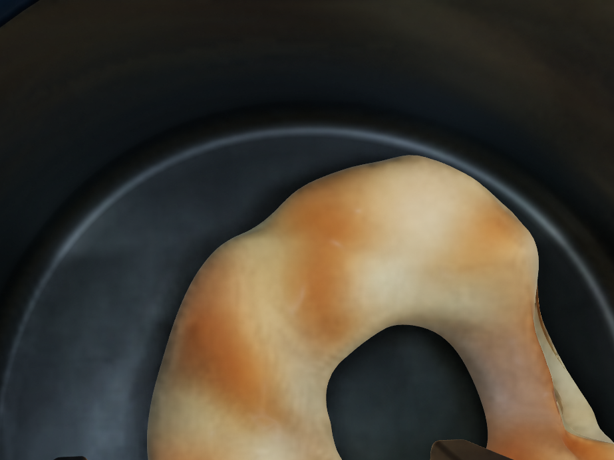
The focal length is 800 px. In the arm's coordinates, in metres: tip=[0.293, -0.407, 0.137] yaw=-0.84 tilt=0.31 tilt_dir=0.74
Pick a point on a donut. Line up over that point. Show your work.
Donut: at (343, 289)
Going straight down, the gripper lands at: (239, 440)
Gap right in the picture ≈ 0.022 m
Gap up in the picture ≈ 0.027 m
Picture right, in the arm's axes = (cos(yaw), sin(yaw)) = (cos(-0.84), sin(-0.84)) = (0.667, -0.745)
Picture up, in the arm's axes = (-sin(yaw), cos(yaw)) = (0.745, 0.667)
Move = gap right × picture right + gap up × picture up = 0.022 × (0.667, -0.745) + 0.027 × (0.745, 0.667) = (0.035, 0.002) m
Goal = tip + move = (0.293, -0.407) + (0.035, 0.002) = (0.328, -0.405) m
Length of the move = √(0.035² + 0.002²) = 0.035 m
Lined up already (within 0.02 m)? 0.035 ≥ 0.02, so no
